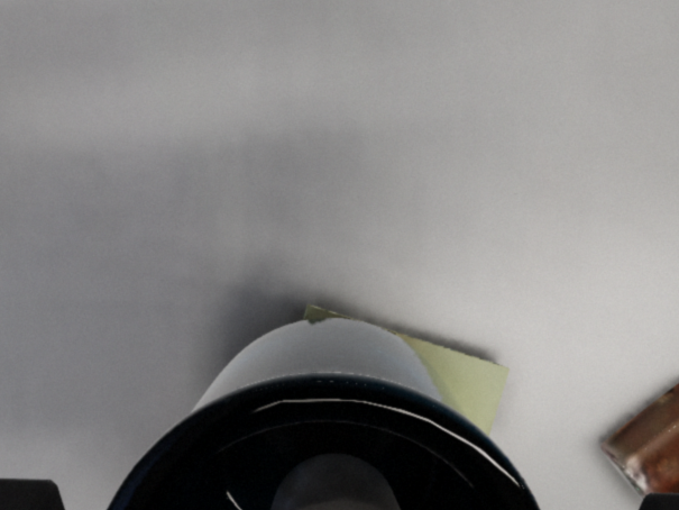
Point (349, 51) lies at roughly 8.8 inches from the camera.
Point (1, 48) lies at roughly 8.7 inches from the camera.
Point (546, 18) lies at roughly 8.7 inches from the camera.
Point (652, 422) lies at roughly 8.9 inches from the camera.
